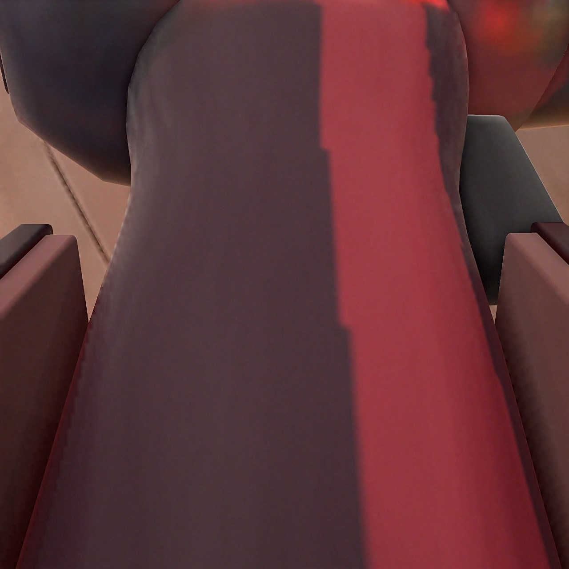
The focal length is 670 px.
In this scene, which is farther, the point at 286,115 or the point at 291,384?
the point at 286,115

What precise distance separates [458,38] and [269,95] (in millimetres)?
36

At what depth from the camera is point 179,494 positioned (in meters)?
0.04

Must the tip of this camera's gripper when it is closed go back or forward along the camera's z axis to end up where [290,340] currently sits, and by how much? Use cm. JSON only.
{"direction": "back", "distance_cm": 2.3}

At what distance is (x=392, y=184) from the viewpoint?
2.76 inches

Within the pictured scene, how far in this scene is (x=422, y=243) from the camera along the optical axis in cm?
6.6

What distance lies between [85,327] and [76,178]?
27.9 centimetres

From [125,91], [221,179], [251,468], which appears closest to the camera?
[251,468]

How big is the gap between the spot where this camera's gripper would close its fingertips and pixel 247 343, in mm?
24

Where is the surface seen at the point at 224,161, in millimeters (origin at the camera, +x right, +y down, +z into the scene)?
(-6, -13, 69)

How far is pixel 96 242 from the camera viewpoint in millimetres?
327

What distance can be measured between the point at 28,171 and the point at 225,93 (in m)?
0.29

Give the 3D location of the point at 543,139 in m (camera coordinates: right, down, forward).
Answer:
(0.118, -0.066, 0.306)

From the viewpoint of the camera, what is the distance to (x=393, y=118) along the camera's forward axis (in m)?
0.08

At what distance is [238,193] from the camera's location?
66mm

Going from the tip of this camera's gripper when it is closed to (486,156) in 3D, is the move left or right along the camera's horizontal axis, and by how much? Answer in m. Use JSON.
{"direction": "right", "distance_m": 0.028}

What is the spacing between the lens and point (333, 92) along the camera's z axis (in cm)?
7.7

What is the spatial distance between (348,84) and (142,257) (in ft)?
0.11

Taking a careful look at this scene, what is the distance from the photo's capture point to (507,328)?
0.235 ft

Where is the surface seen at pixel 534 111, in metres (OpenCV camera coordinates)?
(0.048, -0.033, 0.129)

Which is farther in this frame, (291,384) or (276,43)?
(276,43)

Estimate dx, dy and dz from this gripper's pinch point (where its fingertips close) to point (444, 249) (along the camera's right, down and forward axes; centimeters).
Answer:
(1.5, -0.8, -1.0)

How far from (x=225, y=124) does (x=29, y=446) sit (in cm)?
3.8

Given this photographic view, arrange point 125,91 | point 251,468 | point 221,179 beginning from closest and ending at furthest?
point 251,468 < point 221,179 < point 125,91

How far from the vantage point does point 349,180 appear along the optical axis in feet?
0.23

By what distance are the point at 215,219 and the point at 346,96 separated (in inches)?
0.99

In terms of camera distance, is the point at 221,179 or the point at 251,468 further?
the point at 221,179
